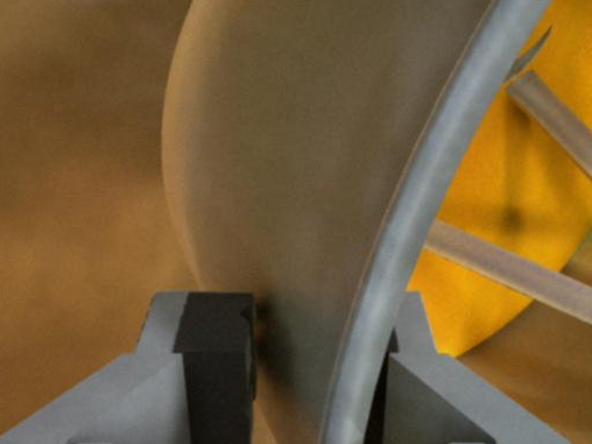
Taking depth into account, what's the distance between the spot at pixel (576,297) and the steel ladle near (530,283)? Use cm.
roughly 1.2 centimeters
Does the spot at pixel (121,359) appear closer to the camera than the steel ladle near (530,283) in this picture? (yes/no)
yes
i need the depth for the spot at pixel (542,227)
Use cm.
roughly 22.3 centimeters
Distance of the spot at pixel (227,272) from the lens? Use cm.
roughly 12.1 centimeters
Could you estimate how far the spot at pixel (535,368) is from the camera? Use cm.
roughly 22.0 centimeters
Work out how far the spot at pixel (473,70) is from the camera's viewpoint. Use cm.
roughly 6.0 centimeters
